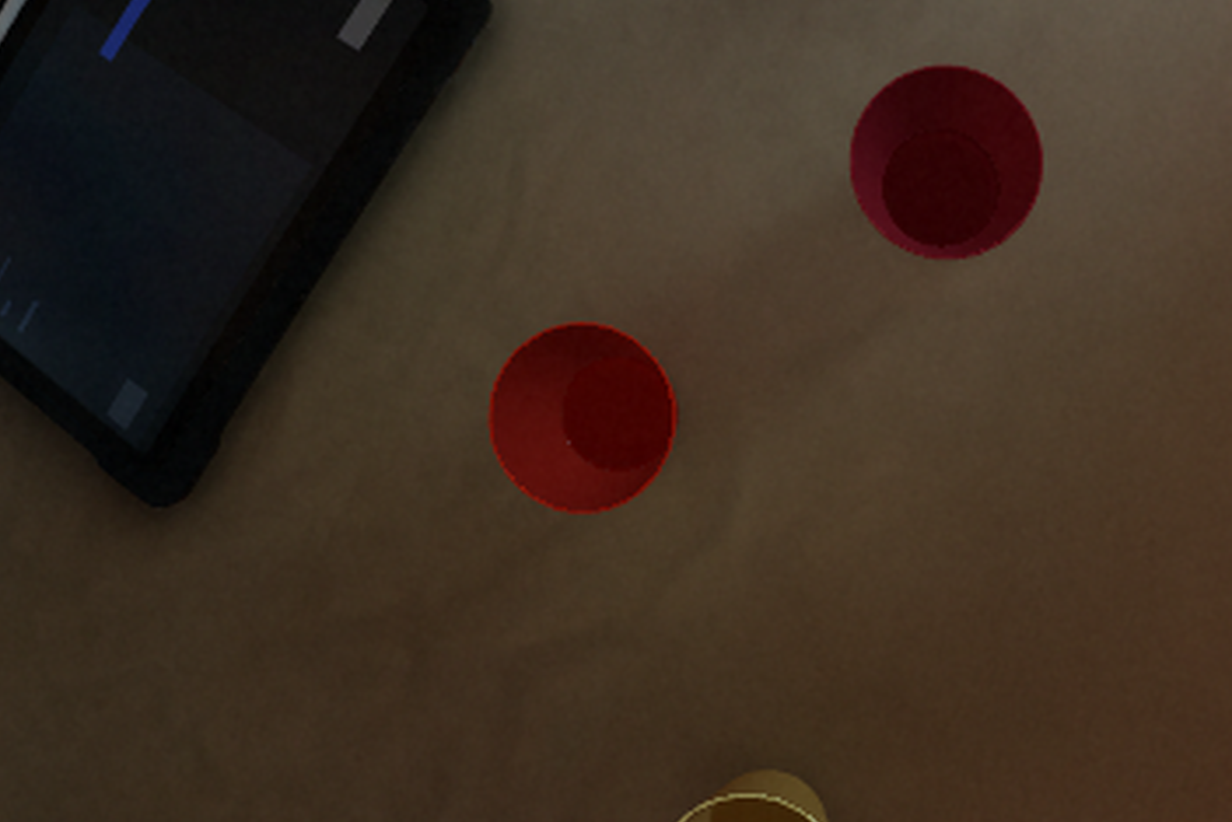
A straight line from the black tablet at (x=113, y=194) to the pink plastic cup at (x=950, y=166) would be 16.4 inches long.
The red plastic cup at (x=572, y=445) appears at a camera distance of 27.4 inches.
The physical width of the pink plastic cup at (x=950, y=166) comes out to 3.2 inches.
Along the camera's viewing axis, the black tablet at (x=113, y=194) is 29.9 inches out.
